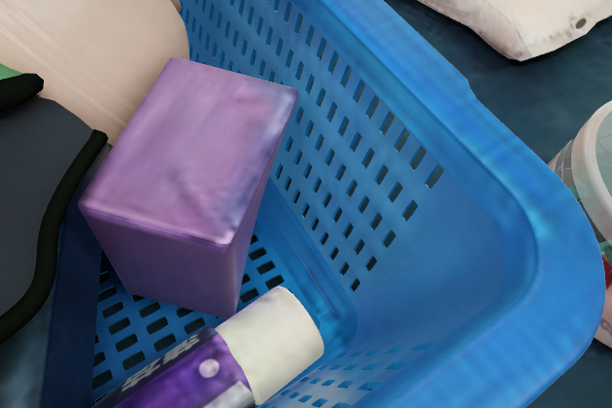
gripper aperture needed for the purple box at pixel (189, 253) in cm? ~4.8 cm
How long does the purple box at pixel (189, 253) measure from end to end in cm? ~8.9 cm
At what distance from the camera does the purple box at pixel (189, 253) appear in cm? ~13.6 cm
